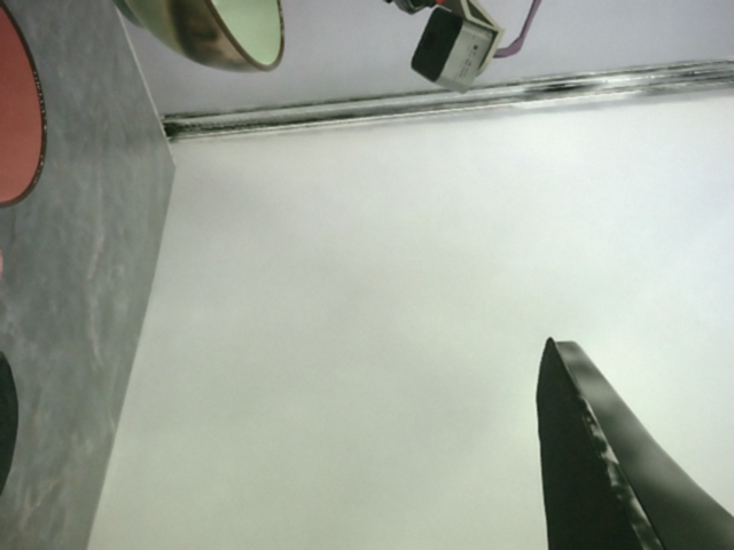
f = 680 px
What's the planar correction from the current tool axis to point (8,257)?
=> Go 23 cm left and 12 cm down.
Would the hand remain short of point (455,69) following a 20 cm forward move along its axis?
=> Yes
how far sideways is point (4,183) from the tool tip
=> I'd say 13 cm left.
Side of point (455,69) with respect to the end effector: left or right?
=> Looks like right.
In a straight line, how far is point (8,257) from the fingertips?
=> Something like 42 cm.
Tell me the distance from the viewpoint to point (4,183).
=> Estimated at 28 cm.
